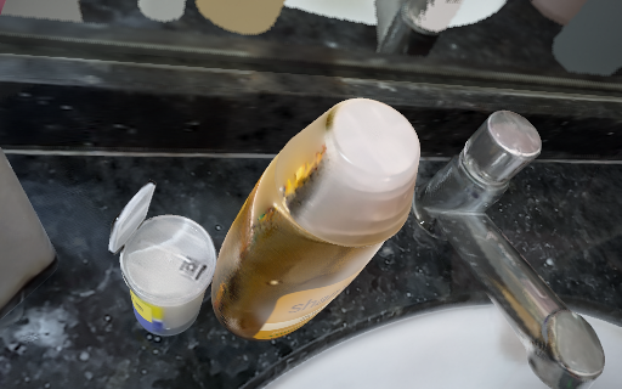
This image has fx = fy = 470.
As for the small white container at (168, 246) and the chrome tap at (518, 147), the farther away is the chrome tap.
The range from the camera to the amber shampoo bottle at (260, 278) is 15.7cm.
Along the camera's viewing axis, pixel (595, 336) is 20.2cm out.
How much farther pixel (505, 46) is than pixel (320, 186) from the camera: 14.2cm.
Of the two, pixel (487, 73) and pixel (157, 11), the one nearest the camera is pixel (157, 11).
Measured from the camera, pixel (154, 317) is 19.3cm away.
